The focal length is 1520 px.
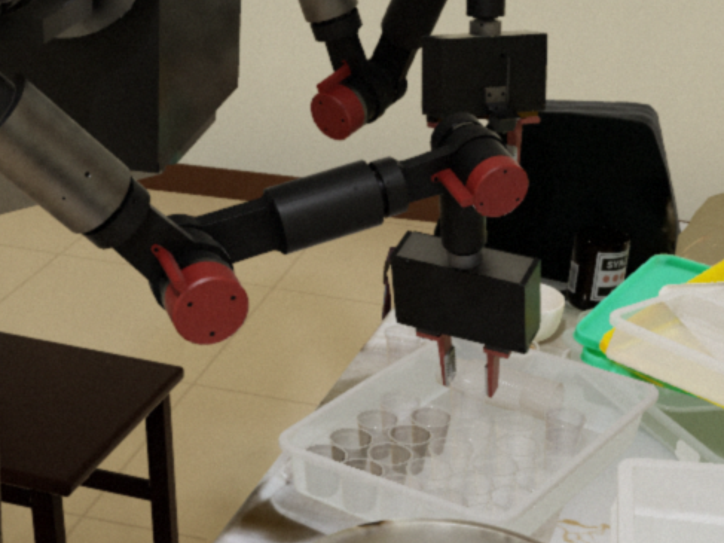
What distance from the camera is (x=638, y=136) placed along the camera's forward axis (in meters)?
1.954

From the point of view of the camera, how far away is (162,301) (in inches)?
48.15

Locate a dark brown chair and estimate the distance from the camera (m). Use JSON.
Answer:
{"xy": [67, 408], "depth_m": 2.364}

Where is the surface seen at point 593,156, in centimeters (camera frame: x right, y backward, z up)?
(30.3, -198.1, 15.0)

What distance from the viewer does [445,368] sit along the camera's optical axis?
1556mm

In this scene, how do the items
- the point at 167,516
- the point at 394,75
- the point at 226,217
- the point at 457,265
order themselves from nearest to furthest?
the point at 226,217, the point at 457,265, the point at 394,75, the point at 167,516

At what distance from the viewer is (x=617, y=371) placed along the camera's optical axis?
5.220 feet

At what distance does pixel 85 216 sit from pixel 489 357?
512 millimetres

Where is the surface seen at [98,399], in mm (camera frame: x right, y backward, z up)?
(-414, -2398, -202)

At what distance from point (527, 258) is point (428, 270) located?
95 millimetres

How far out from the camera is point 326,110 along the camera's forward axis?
1804 millimetres

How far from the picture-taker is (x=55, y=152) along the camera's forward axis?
3.684ft

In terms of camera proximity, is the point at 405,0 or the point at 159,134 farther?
the point at 405,0

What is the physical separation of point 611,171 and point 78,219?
3.215 feet

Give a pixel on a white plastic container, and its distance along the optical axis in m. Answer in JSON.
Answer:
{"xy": [720, 539], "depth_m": 1.297}

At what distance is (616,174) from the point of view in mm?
1968

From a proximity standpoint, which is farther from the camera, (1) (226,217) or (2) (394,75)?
(2) (394,75)

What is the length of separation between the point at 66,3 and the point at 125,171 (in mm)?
136

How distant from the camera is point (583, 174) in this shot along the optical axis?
198.8cm
